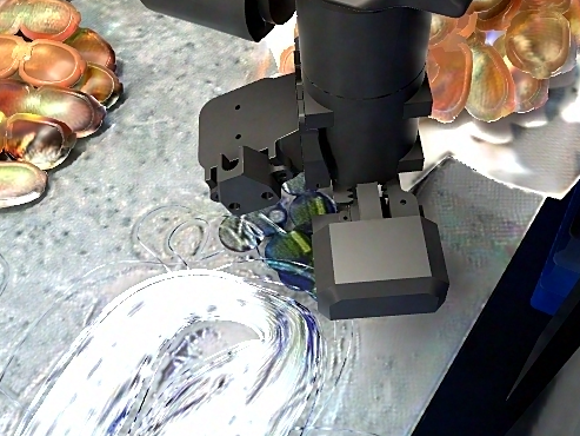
What distance separates the point at 555,338 from the camera?
34.6 inches.
Camera distance of the point at 338,130?
12.3 inches.
How far are the point at 7,81 and the point at 79,30 from each other?
3.0 inches.
Checking: how far is the point at 312,110 from my camera right now?
12.0 inches.
How much distance separates the camera from the point at 410,48?
10.9 inches.
Of the two, the point at 79,30 and the point at 379,60, which is closest to the camera?
The point at 379,60.
What is the depth value of the point at 7,81?
20.1 inches.
